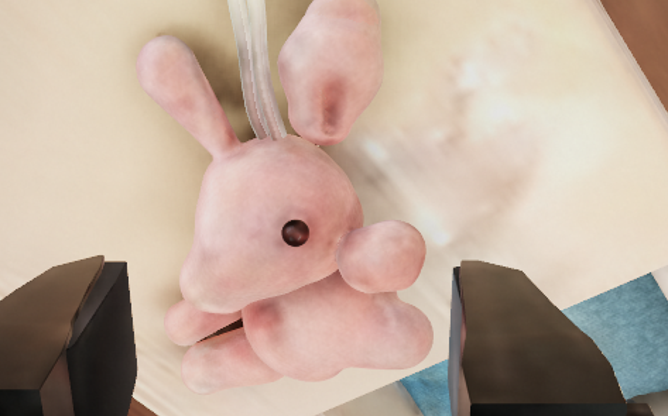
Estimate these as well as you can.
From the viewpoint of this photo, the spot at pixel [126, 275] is 14.4 centimetres away.
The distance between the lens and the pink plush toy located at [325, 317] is 18.6 centimetres.
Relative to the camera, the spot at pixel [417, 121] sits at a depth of 18.3 centimetres.
